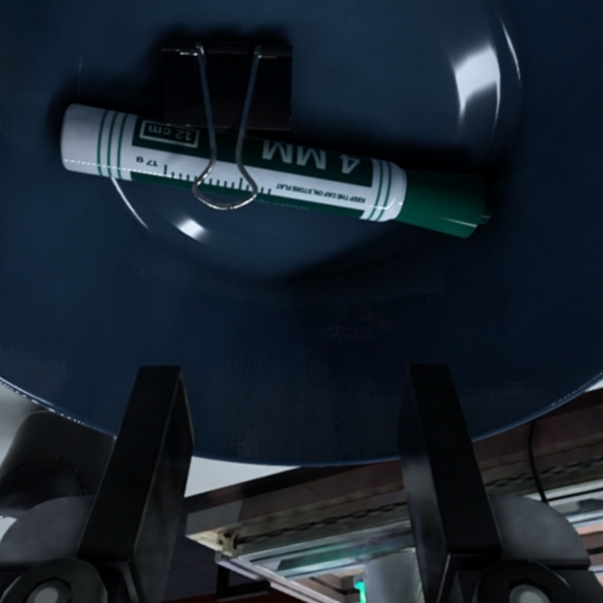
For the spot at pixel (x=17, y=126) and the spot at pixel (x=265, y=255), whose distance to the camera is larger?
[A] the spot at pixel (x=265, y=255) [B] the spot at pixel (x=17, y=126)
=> A
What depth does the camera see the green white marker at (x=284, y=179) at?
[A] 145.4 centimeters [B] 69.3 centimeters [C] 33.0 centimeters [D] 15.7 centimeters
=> D
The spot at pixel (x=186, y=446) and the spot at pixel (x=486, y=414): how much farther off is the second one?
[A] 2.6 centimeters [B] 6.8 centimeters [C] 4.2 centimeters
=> B
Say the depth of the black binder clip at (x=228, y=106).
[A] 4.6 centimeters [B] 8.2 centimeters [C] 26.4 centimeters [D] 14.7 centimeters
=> D
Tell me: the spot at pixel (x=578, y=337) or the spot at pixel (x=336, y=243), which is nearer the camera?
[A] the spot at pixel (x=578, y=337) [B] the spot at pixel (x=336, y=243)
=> A
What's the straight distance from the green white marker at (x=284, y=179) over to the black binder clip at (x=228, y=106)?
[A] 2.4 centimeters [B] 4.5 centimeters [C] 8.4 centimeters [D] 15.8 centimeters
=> A
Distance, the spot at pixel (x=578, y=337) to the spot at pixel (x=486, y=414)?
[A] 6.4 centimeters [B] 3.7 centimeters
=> B
